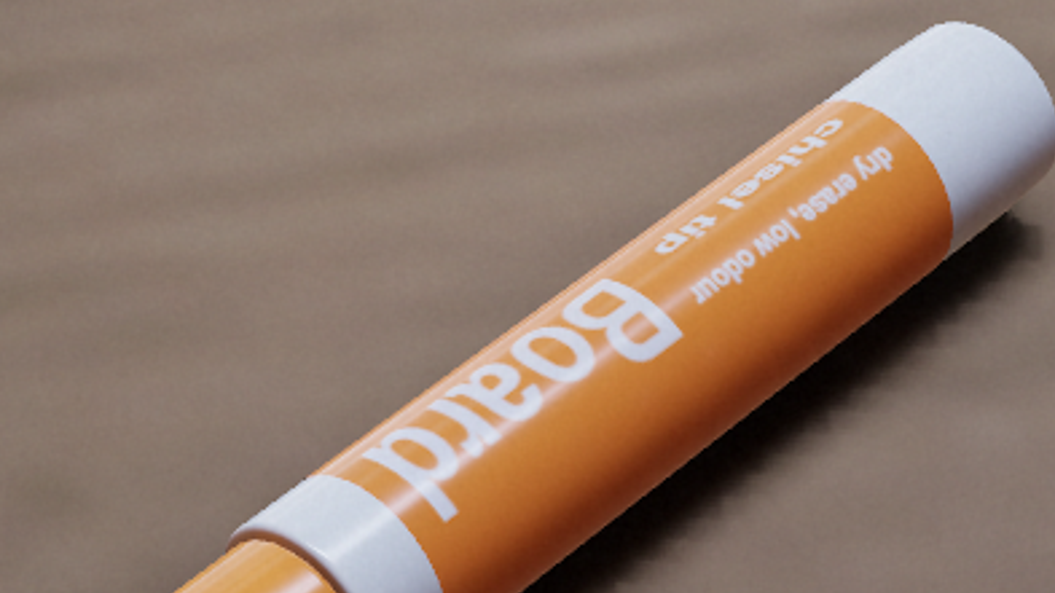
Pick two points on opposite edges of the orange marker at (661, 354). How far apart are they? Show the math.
True span ≈ 1.8 cm
Opposite edges: (595, 268), (723, 434)
Span in the image = √((723 - 595)² + (434 - 268)²) = 210 px
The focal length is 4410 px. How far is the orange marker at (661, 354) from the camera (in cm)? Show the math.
Distance = focal length · true span / span in the image = 4410 · 1.8 / 210 = 37.8 cm
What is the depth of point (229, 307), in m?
0.407
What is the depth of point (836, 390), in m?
0.398
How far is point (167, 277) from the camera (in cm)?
41.0
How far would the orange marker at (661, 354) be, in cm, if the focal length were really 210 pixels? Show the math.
Distance = focal length · true span / span in the image = 210 · 1.8 / 210 = 1.8 cm
